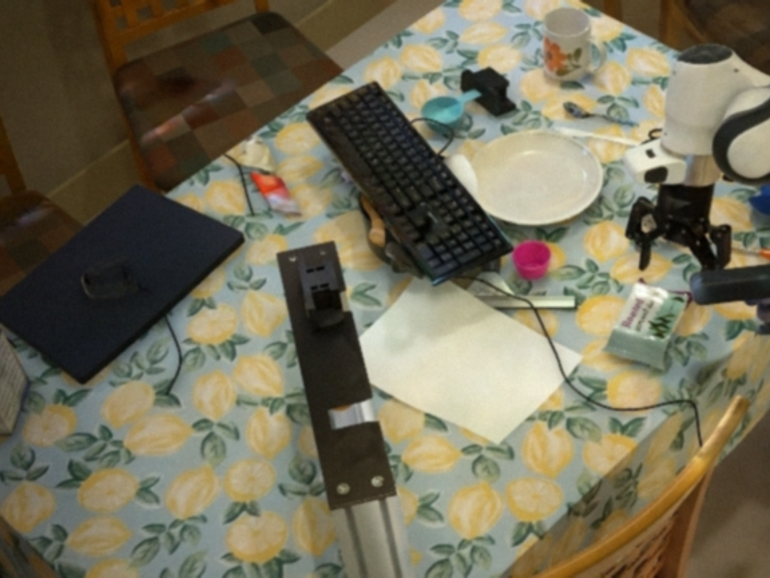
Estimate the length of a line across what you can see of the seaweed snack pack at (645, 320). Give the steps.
Real span: about 8.2 cm
Endpoints: (621, 310), (672, 332)
Apparent span = sqrt((672 - 621)^2 + (332 - 310)^2) = 56 px
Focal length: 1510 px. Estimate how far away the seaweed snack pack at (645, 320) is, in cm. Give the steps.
Distance from the camera = focal length * real span / apparent span = 1510 * 8.2 / 56 = 221.1 cm
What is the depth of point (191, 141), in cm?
301.2
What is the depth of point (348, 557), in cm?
176.9
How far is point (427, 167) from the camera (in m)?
2.308
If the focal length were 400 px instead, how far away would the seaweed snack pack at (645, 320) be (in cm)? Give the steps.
Distance from the camera = focal length * real span / apparent span = 400 * 8.2 / 56 = 58.6 cm
